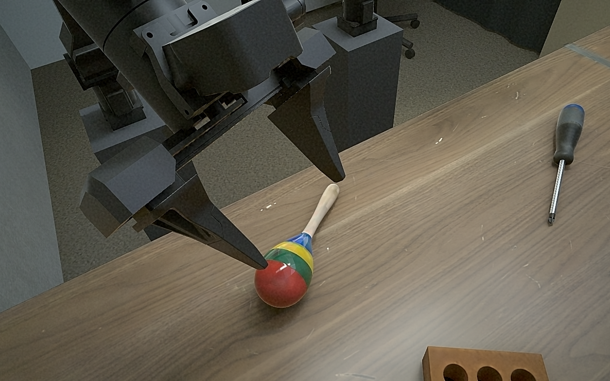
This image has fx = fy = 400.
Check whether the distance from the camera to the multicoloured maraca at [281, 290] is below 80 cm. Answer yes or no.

Yes.

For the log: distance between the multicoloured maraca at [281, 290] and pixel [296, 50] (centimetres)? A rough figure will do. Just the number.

27

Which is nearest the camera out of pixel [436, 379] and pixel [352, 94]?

pixel [436, 379]

